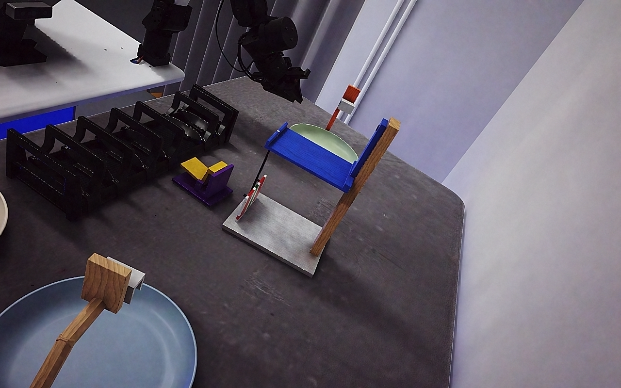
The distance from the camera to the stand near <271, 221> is 700 mm.
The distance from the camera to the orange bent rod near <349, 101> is 928 mm.
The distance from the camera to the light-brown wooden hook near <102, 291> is 297 mm.
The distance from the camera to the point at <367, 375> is 548 mm.
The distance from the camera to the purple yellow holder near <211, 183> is 654 mm.
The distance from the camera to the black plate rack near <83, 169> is 597 mm.
